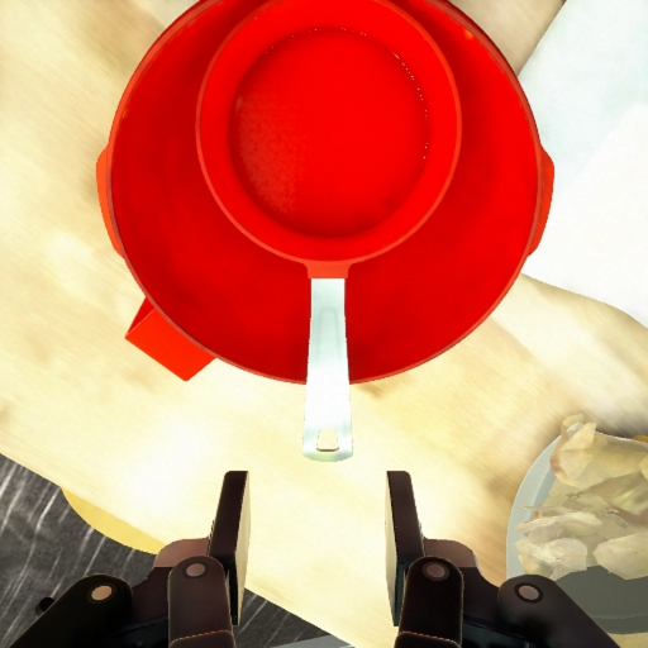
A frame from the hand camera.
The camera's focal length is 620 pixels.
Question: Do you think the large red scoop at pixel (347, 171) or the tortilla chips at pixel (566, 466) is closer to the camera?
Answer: large red scoop

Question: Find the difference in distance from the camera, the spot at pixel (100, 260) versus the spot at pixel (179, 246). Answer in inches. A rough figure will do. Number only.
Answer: 2

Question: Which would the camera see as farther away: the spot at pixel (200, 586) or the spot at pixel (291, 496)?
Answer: spot at pixel (291, 496)

